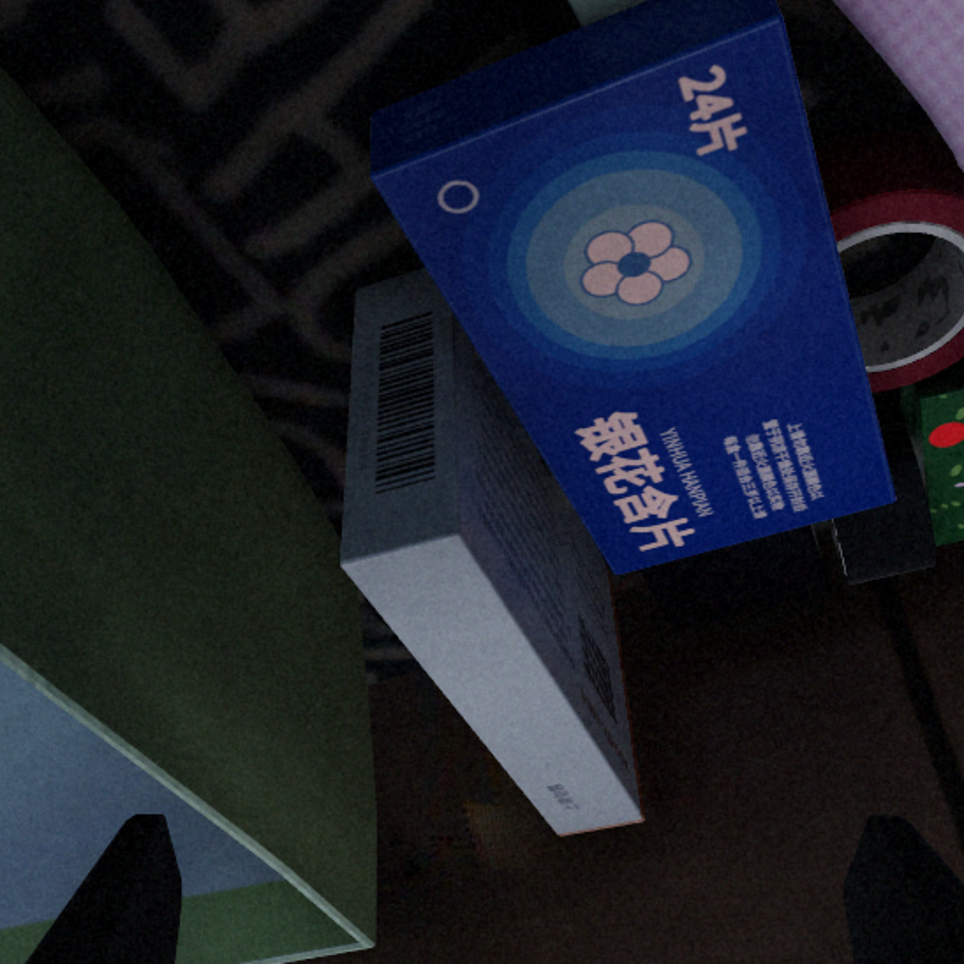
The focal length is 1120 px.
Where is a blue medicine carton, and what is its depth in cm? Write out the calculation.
Pixel: (598, 314)
Edge pixels: (486, 366), (831, 226)
Size in the image = √((831 - 486)² + (366 - 226)²) = 372 px
Real size ≈ 5.5 cm
Distance = focal length × real size / size in the image = 1120 × 5.5 / 372 = 16.6 cm
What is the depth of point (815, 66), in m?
0.182
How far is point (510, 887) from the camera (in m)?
0.257
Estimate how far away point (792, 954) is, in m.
0.220
